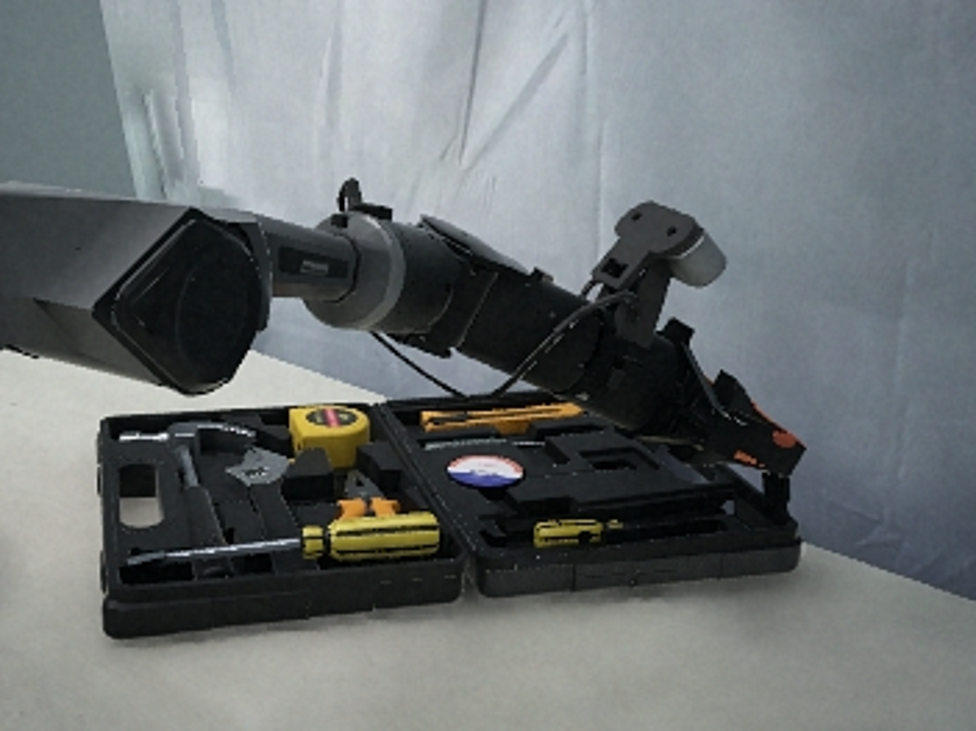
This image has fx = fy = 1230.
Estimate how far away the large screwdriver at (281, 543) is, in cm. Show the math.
Actual span ≈ 16.7 cm
Endpoints: (145, 554), (439, 532)
Span in the image = √((439 − 145)² + (554 − 532)²) = 295 px
Distance = focal length × actual span / span in the image = 1230 × 16.7 / 295 = 69.6 cm
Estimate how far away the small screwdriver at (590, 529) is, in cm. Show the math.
Actual span ≈ 5.6 cm
Endpoints: (534, 535), (622, 526)
Span in the image = √((622 − 534)² + (535 − 526)²) = 88 px
Distance = focal length × actual span / span in the image = 1230 × 5.6 / 88 = 78.3 cm
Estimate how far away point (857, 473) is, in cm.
84.9
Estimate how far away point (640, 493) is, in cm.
79.0
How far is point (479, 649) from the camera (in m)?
0.66
